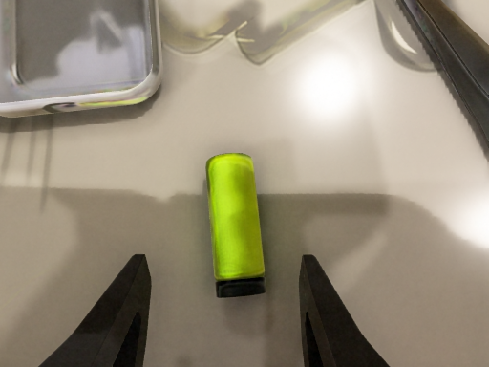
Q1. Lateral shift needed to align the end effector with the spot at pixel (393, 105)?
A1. 64 mm right.

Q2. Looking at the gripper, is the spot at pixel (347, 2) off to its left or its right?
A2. Right.

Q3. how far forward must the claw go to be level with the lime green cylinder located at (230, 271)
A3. 9 mm.

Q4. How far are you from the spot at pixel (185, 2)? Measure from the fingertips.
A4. 115 mm.

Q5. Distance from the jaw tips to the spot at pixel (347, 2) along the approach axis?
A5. 108 mm.

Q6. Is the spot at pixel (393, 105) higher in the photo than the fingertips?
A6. Yes.

